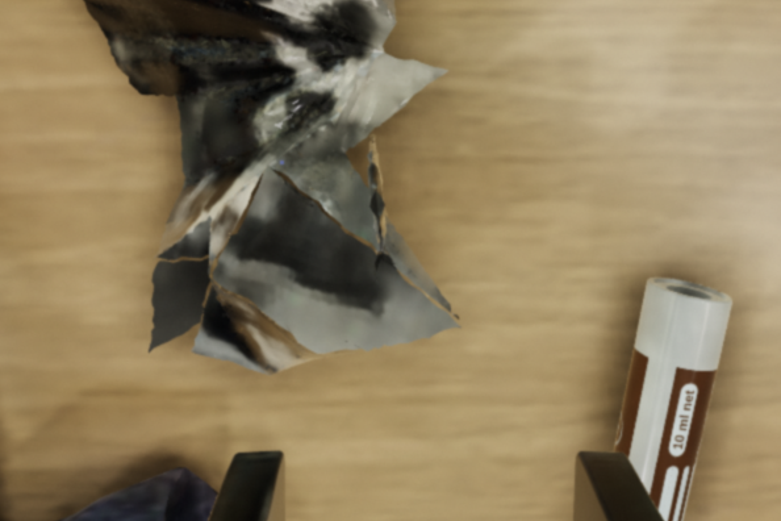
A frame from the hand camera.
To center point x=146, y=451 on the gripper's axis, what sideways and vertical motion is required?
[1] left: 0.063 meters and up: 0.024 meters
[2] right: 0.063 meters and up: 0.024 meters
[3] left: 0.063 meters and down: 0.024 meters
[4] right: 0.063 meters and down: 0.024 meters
3
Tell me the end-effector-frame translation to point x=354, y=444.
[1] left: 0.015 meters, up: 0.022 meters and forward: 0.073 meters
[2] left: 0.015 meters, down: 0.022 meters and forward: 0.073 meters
2
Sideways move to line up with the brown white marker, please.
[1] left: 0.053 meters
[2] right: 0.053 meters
2
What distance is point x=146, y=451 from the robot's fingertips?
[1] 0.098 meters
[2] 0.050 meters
1
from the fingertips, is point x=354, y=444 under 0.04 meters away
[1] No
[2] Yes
1
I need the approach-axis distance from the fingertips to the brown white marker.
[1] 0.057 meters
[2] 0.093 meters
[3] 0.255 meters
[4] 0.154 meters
1
